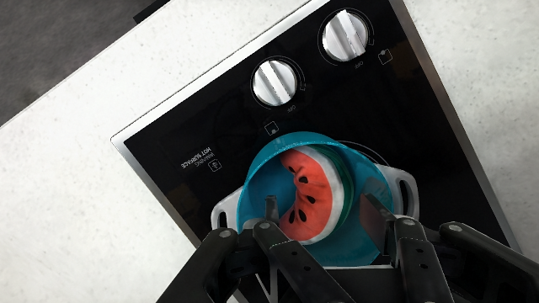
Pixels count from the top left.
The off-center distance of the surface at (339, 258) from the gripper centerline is 0.027 meters right.
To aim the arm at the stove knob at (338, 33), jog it 0.029 meters right and 0.125 meters up.
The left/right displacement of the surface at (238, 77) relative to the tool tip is 0.061 meters left.
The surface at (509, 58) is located 0.244 meters from the end effector's fingertips.
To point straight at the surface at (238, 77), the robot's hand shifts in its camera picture up.
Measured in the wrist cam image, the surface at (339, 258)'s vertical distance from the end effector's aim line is 0.062 meters down.
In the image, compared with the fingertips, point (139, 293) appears lower.
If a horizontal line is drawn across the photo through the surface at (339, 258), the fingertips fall above it.
